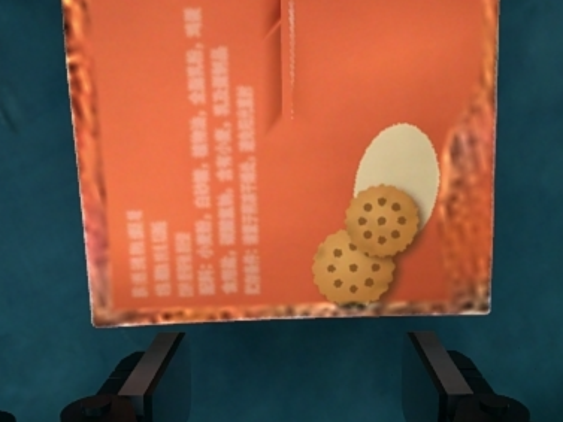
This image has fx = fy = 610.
Looking at the spot at [430, 41] and the spot at [551, 236], the one further back is the spot at [551, 236].
The spot at [102, 54] has a depth from the camera of twelve centimetres.
The camera is separated from the spot at [466, 270] by thirteen centimetres.
Of the pair the spot at [542, 5] and the spot at [226, 239], the one farther out is the spot at [542, 5].
